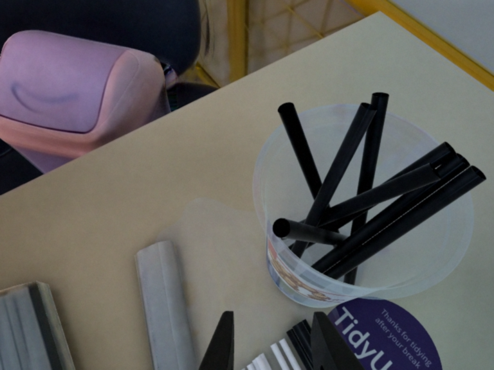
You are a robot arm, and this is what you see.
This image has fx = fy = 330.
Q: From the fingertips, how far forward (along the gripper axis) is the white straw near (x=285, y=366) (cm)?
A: About 10.2 cm, forward only.
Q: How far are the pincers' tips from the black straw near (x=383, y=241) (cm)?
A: I'd put it at 16.7 cm.
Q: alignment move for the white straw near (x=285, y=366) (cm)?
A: Adjust 2.6 cm right and 20.3 cm down.
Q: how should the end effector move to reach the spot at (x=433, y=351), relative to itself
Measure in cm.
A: 16.8 cm right, 20.3 cm down and 11.7 cm forward in the hand's frame.
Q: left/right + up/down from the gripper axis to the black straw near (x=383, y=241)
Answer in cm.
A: The sideways and vertical offset from the gripper's axis to the black straw near (x=383, y=241) is 9.3 cm right and 6.9 cm down.
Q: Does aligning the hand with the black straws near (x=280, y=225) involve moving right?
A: yes
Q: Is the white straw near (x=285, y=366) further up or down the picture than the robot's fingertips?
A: The white straw near (x=285, y=366) is further down in the picture.
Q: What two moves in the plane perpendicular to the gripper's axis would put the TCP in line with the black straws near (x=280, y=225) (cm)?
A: Aligning the claw with the black straws near (x=280, y=225) in the gripper frame takes 1.1 cm right and 2.9 cm down.
